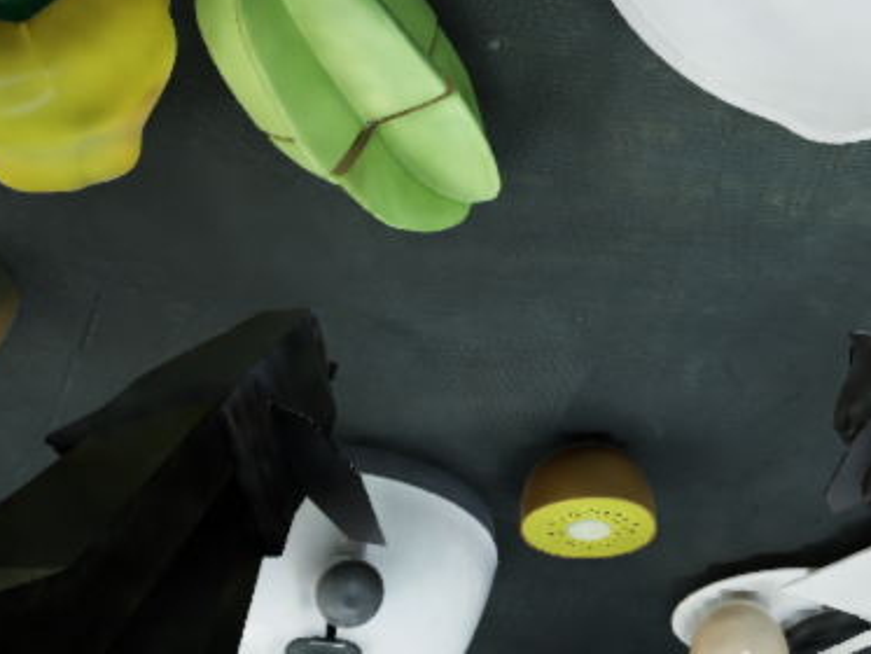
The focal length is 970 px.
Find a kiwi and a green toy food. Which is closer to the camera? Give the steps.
Kiwi: at (610, 515), depth ≈ 31.6 cm
Green toy food: at (342, 59), depth ≈ 17.6 cm
Depths: 17.6 < 31.6
Closer to the camera: green toy food
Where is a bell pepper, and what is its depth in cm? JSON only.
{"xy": [38, 80], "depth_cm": 16.0}
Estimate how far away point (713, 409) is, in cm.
32.0
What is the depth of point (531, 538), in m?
0.328
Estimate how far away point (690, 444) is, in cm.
33.7
